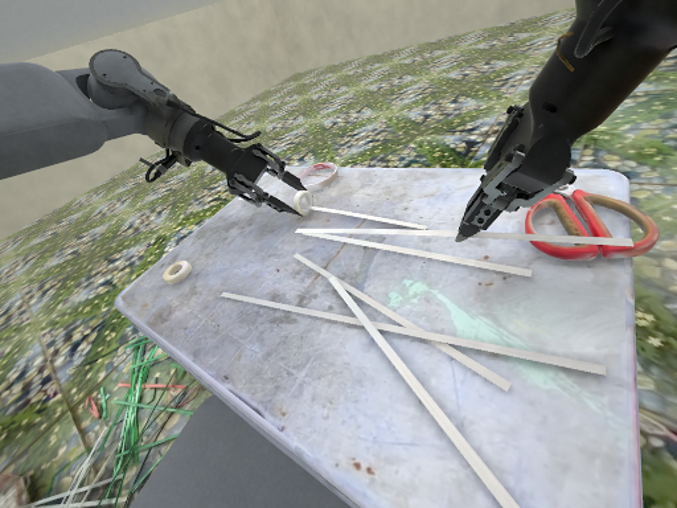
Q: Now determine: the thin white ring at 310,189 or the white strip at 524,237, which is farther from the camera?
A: thin white ring
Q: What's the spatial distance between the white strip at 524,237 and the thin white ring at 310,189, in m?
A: 0.372
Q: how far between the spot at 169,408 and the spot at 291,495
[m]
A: 0.654
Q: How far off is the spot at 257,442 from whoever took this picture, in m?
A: 0.459
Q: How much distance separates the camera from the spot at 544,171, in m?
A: 0.171
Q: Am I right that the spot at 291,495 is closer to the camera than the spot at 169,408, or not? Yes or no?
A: yes
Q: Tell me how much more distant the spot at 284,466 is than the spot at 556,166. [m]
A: 0.254
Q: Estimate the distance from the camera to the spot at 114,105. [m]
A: 0.380
